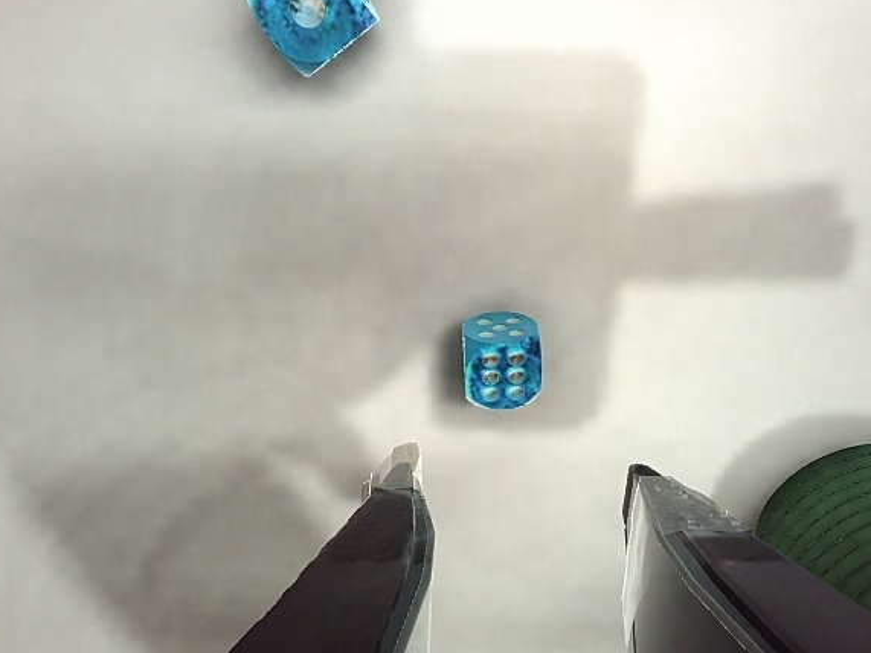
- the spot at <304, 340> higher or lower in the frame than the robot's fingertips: higher
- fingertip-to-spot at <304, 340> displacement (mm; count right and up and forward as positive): -34, +2, +40
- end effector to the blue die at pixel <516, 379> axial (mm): 28
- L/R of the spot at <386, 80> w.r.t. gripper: left
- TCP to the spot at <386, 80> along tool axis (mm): 40
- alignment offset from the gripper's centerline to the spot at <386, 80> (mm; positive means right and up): -18, +44
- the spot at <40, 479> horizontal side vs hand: left
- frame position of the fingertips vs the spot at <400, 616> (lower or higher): higher
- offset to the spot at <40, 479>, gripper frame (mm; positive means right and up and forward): -87, -27, +40
